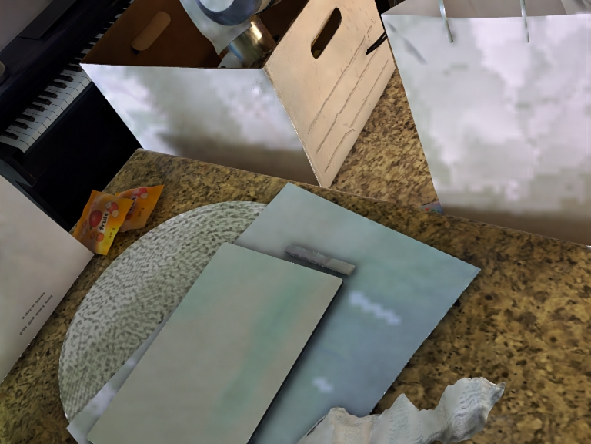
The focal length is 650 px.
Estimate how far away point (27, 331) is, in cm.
91.1
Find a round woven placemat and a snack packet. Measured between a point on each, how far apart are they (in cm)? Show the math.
Round woven placemat: at (98, 327), depth ≈ 88.9 cm
Snack packet: at (143, 198), depth ≈ 100.1 cm
Gap in the image plane ≈ 18.4 cm
Depth gap = 100.1 - 88.9 = 11.2 cm
Total distance = √(gap in the image plane² + depth gap²) = √(18.4² + 11.2²) = 21.5 cm
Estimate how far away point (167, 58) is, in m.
1.251
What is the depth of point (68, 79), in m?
1.917
